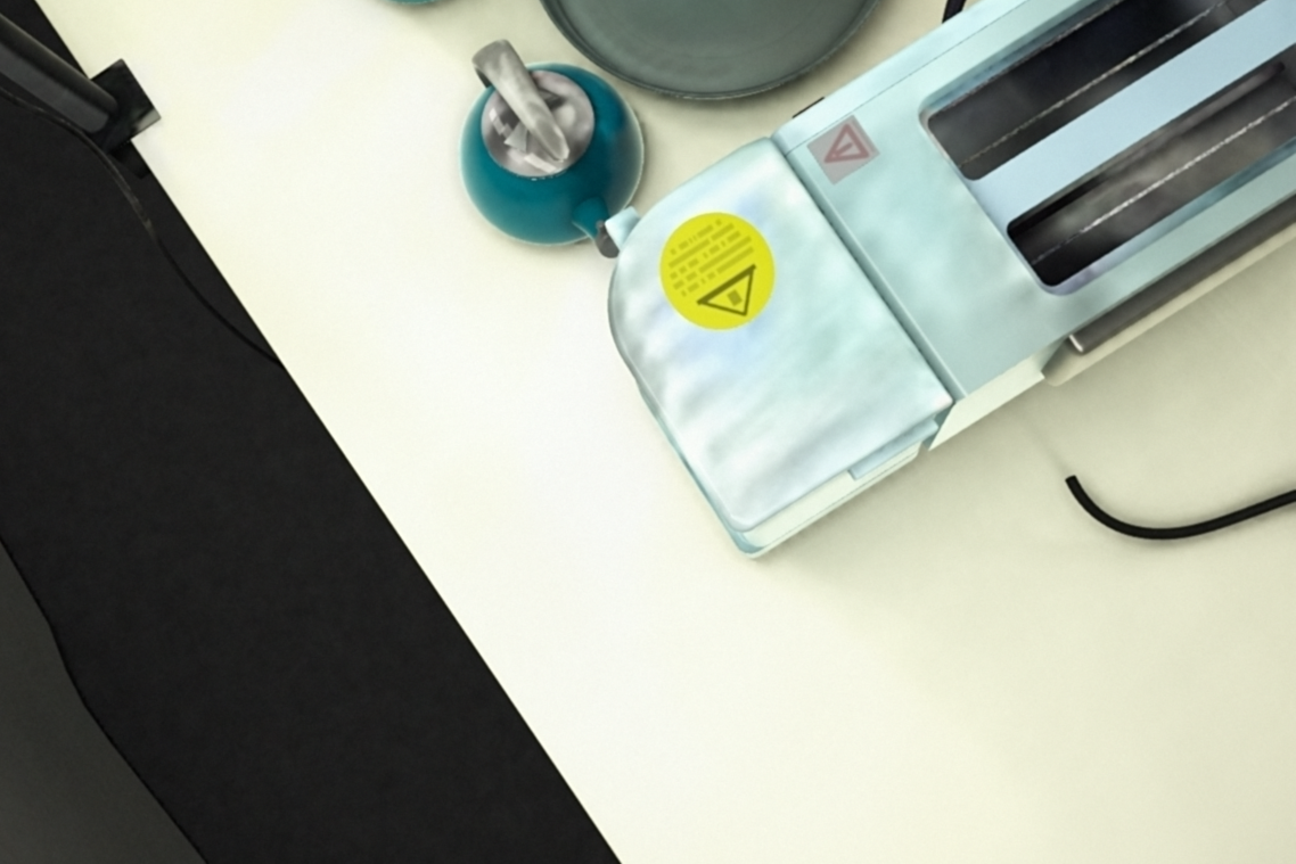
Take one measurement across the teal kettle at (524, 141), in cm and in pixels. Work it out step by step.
True size ≈ 11.9 cm
Endpoints: (461, 130), (642, 164)
Apparent size = √((642 − 461)² + (164 − 130)²) = 184 px
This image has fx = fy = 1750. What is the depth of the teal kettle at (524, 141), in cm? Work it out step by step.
Depth = focal length × true size ÷ apparent size = 1750 × 11.9 ÷ 184 = 113.2 cm
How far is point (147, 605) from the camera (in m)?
1.939
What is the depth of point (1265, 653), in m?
1.048
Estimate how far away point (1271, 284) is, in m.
1.095
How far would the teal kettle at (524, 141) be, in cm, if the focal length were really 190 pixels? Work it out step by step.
Depth = focal length × true size ÷ apparent size = 190 × 11.9 ÷ 184 = 12.3 cm
